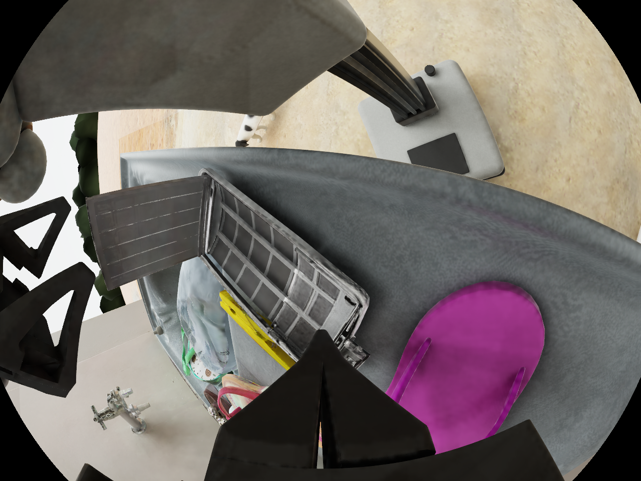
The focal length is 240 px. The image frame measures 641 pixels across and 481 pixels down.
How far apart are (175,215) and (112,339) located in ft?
2.642

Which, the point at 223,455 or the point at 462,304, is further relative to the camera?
the point at 462,304

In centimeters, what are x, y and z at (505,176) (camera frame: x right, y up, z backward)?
(77.0, 26.6, -76.7)

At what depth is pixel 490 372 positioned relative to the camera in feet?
0.253

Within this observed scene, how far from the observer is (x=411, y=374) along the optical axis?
9.2 cm

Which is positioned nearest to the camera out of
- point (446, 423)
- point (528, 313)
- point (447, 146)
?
point (528, 313)

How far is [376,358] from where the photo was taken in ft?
0.415

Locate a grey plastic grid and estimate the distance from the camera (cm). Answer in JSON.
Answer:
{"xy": [317, 289], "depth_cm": 13.3}

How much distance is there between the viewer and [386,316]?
0.116 meters

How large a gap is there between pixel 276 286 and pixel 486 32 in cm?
129.4

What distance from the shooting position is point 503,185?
2.565 ft

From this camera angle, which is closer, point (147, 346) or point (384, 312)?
point (384, 312)

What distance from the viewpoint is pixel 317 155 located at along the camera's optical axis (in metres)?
0.093

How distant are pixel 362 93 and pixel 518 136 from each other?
766 millimetres

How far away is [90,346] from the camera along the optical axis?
1.575 feet

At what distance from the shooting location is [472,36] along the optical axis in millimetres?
636

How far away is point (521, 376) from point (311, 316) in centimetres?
12.1

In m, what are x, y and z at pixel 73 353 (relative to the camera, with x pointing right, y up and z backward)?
(-0.143, -0.065, -0.074)
